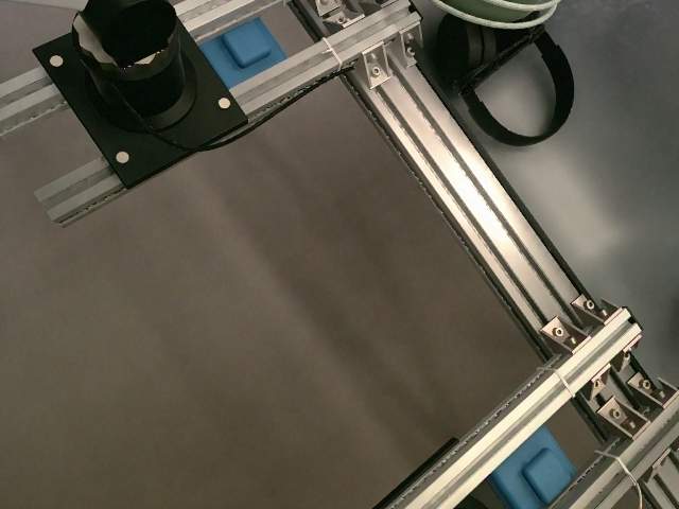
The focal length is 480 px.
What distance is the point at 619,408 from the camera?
0.51 metres

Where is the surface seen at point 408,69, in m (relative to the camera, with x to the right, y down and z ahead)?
(0.077, -0.205, 0.534)

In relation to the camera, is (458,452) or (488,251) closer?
(458,452)

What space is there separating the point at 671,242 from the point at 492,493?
348 millimetres

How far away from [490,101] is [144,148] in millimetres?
365

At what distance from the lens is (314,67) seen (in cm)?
47.6

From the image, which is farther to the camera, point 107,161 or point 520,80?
point 520,80

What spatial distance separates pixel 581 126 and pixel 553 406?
1.035 ft

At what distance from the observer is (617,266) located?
0.53 meters

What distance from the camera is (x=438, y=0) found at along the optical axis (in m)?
0.45

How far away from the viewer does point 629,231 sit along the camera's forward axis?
0.54 m

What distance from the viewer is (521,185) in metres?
0.52

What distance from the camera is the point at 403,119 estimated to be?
52.3 cm

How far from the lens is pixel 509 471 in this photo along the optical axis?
18.91 inches

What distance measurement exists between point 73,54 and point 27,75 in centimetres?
4.4

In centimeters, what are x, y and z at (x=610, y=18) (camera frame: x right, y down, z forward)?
(33.4, -29.0, 59.4)

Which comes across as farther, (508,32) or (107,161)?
(508,32)
